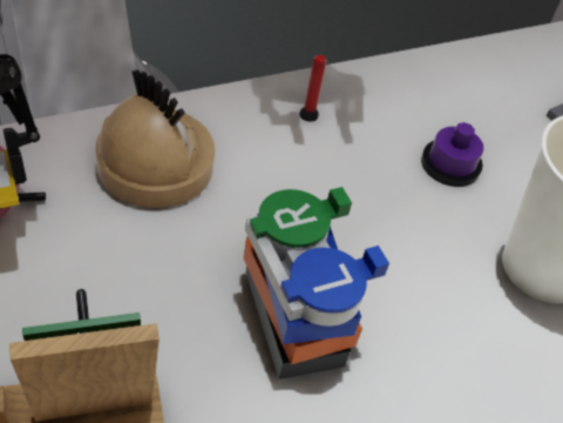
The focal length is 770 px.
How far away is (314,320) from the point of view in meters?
0.43

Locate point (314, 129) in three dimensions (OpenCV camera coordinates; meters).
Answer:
(0.027, -0.067, 0.634)

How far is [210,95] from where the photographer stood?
64.6 cm

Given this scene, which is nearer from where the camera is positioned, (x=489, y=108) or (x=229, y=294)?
(x=229, y=294)

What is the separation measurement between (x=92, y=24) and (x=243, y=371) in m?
0.81

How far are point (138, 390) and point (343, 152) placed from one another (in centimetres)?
28.0

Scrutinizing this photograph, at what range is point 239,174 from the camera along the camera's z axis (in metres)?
0.59

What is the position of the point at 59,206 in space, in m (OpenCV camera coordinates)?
(-0.159, -0.004, 0.547)

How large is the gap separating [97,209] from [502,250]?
0.30 m

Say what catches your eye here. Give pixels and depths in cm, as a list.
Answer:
- lidded container (333, 276): 44.0 cm
- blue box (299, 327): 43.8 cm
- eye (137, 131): 52.9 cm
- black rectangular block (337, 361): 48.2 cm
- purple cylinder (461, 161): 59.6 cm

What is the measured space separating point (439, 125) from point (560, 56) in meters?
0.17

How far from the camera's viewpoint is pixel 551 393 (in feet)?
1.64

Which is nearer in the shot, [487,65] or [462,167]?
[462,167]

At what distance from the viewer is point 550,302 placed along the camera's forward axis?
1.794 feet

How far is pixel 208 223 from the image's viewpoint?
554mm

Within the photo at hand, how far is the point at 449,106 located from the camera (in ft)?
2.22

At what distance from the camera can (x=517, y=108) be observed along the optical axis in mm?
685

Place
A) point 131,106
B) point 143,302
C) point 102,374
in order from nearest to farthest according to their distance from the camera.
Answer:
1. point 102,374
2. point 143,302
3. point 131,106
